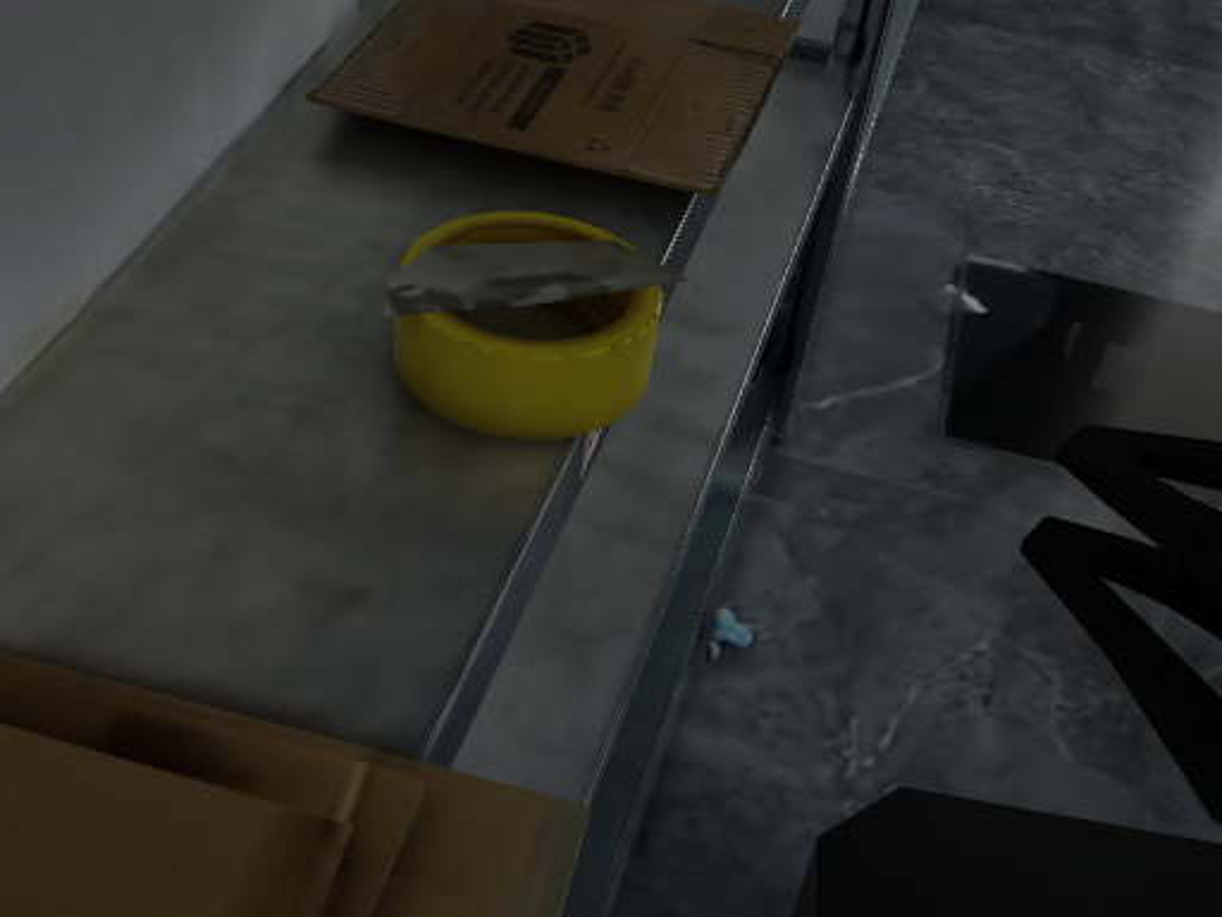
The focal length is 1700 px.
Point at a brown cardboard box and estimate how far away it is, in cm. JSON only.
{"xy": [640, 53], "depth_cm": 80.8}
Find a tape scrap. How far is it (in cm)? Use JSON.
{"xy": [514, 273], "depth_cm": 61.7}
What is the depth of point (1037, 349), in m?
2.178
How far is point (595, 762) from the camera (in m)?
1.015
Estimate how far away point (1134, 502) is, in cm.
36.7
